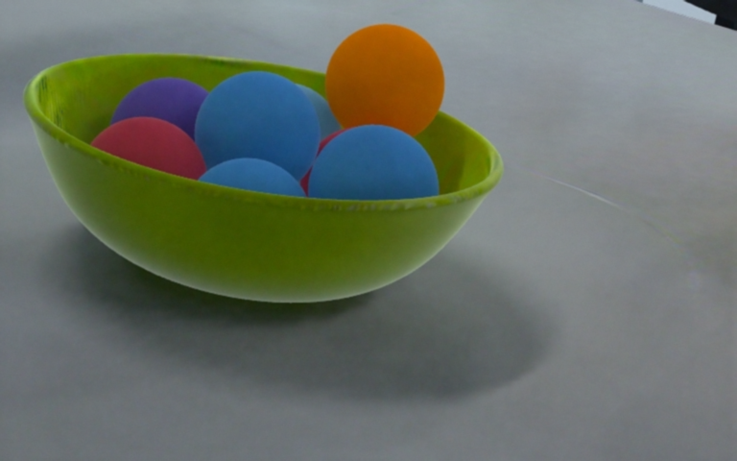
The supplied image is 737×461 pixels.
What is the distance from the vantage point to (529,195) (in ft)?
2.499

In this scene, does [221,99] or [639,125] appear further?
[639,125]

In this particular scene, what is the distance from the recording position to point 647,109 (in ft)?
2.992

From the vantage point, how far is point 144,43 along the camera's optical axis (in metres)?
0.863

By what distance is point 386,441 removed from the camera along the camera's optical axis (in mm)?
539

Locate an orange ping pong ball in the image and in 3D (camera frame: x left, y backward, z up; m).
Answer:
[369, 68], at (0.000, -0.640, 0.052)

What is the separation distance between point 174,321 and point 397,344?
6.8cm

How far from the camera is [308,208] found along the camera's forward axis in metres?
0.558

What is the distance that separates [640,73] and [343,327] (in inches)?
15.94

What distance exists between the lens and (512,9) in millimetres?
1053

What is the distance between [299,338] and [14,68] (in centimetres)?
25.4

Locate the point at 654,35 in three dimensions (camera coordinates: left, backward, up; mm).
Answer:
(-152, -1056, 104)

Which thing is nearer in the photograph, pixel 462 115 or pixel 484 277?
pixel 484 277

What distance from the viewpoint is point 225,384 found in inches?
21.84

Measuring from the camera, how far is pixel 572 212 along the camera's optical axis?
0.752 metres

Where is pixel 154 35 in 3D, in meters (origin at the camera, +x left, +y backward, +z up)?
(0.095, -0.879, 0.086)

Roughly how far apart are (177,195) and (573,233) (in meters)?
0.213
